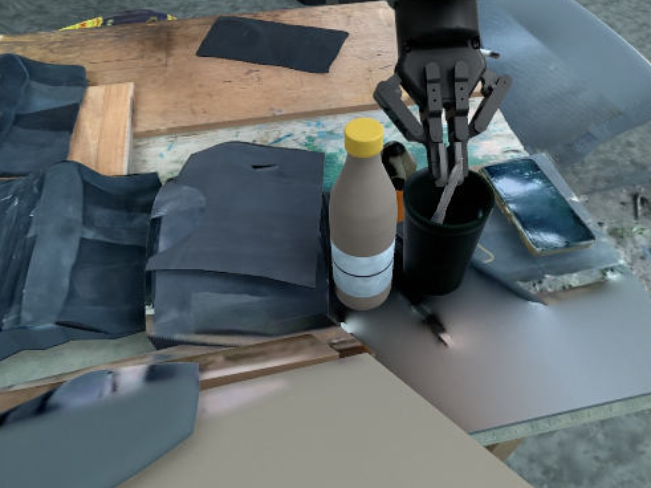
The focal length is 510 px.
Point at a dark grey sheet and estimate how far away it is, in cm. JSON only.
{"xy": [256, 45], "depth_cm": 86.5}
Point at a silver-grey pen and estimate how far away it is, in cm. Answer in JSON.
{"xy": [458, 171], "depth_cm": 44.6}
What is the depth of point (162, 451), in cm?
39.7
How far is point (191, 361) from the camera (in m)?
0.461
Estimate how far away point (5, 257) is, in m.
0.521
